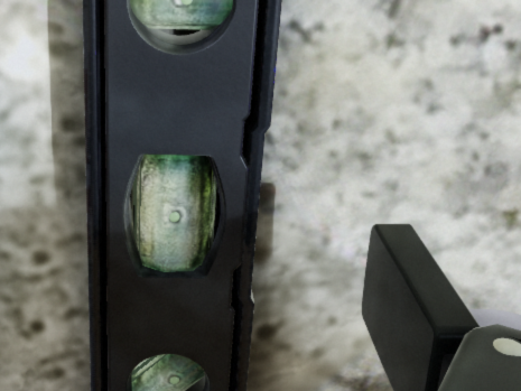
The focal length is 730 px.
If you compare the point at (50,64) and the point at (503,126), the one nearest the gripper jaws is the point at (50,64).
The straight-line distance between the gripper tips and the point at (327,126) is 4.7 centimeters.
